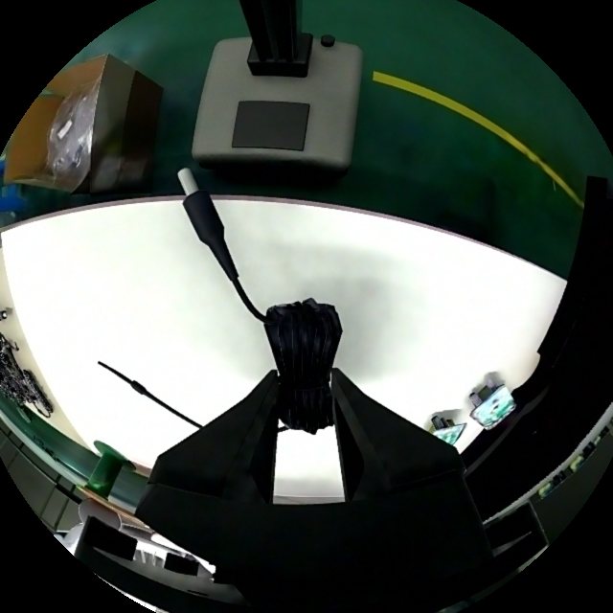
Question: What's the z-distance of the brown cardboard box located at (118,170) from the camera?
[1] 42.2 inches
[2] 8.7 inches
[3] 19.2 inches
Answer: 3

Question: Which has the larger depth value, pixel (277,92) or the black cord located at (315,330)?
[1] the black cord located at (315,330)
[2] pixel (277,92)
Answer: 2

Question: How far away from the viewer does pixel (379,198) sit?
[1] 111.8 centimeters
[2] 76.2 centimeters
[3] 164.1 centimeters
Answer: 2

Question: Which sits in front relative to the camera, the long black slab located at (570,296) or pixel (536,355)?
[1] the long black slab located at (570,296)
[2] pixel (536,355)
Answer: 1

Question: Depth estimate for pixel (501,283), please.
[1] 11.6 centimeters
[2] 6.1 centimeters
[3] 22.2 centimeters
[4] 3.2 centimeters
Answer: 1

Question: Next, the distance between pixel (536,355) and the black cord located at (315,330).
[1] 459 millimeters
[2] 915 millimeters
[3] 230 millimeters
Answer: 3

